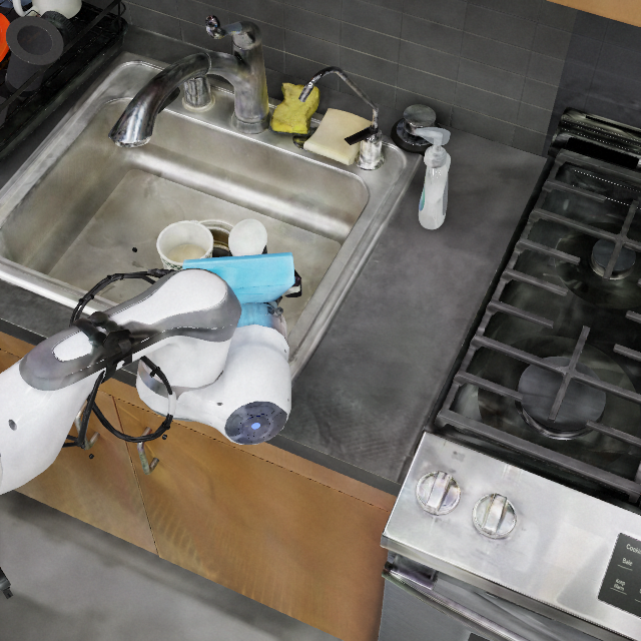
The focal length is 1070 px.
the dark grey flanged cylinder at 32,41 distance to camera (meters) = 1.61
farther target (the spot at 218,210, the spot at 440,556) = spot at 218,210
the spot at 15,150 compared to the spot at 338,430, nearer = spot at 338,430
depth reading for the spot at 134,420 (meters) = 1.61
the spot at 338,430 distance from the dark grey flanged cylinder at 32,41 (meters) = 0.76
